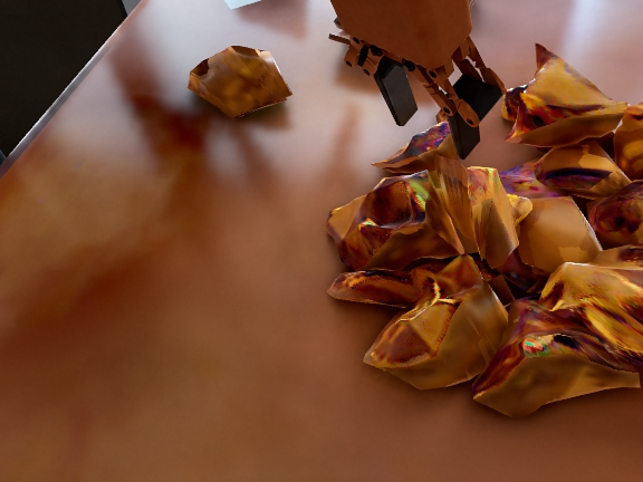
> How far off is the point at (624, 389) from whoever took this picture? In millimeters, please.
324 mm
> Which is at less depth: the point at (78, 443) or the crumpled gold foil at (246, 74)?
the point at (78, 443)
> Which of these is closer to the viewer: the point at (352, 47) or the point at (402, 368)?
the point at (402, 368)
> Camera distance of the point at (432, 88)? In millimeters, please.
347 mm
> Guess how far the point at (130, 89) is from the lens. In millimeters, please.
546 mm
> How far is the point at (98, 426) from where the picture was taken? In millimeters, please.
334 mm
